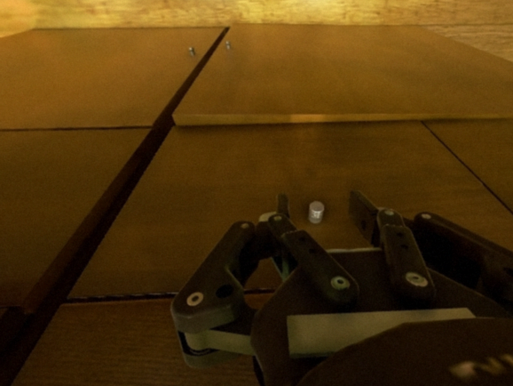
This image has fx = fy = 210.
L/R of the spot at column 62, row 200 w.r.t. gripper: left
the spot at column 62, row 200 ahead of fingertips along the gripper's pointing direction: 41 mm
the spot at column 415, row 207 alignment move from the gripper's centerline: 94 mm right, 15 mm down
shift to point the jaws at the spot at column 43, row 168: 286 mm left, 8 mm up
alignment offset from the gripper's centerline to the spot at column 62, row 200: 234 mm left, 12 mm down
